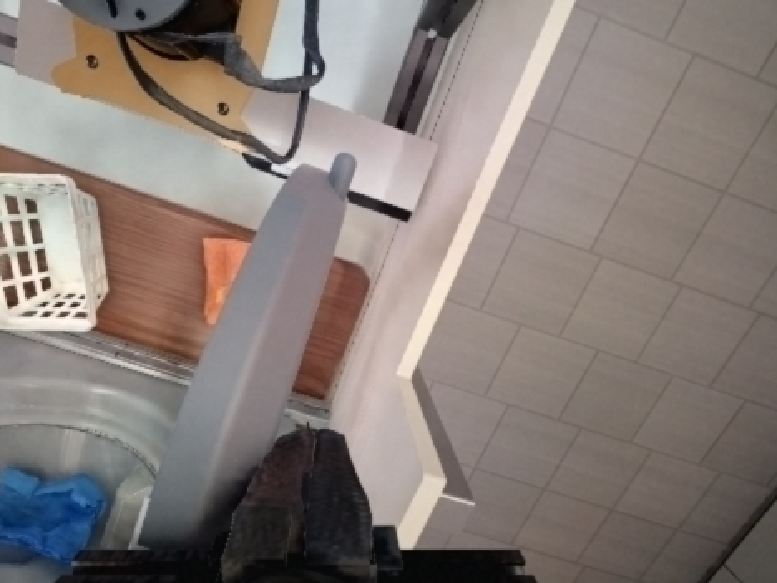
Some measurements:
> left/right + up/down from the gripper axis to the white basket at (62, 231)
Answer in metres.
0.287 metres left, 0.065 metres up
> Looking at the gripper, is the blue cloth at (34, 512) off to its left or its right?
left
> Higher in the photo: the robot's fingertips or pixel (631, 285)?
pixel (631, 285)
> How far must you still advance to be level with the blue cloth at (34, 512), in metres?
0.191 metres
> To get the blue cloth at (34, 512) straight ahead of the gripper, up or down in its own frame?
down
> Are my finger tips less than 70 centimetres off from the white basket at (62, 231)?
yes
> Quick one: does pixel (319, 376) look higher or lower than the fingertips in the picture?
higher
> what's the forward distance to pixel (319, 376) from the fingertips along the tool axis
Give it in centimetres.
31.4 centimetres
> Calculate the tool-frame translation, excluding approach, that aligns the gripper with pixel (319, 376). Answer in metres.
0.012 metres left, 0.105 metres down
